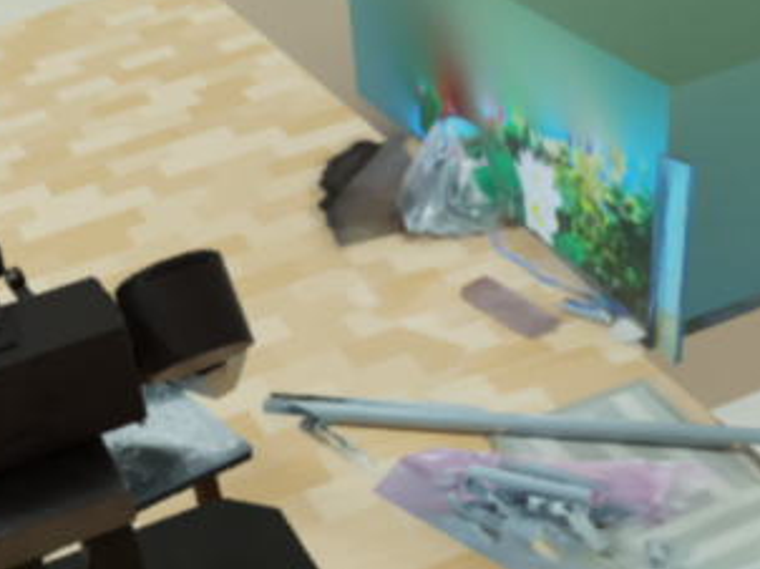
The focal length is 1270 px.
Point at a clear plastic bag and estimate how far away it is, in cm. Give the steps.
Location: (464, 190)
Opposite edges: (450, 113), (450, 236)
Size in the image = 236 - 113 = 123 px
True size ≈ 24.3 cm
Distance from the camera = focal length · true size / size in the image = 1270 · 24.3 / 123 = 250.9 cm
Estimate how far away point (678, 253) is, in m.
2.086
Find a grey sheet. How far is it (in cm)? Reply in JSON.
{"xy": [718, 489], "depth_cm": 196.1}
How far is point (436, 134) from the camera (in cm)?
261.9
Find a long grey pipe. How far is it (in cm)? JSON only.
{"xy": [653, 431], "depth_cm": 205.3}
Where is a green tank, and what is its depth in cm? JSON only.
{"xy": [570, 28], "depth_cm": 220.7}
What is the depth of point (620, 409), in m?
2.138
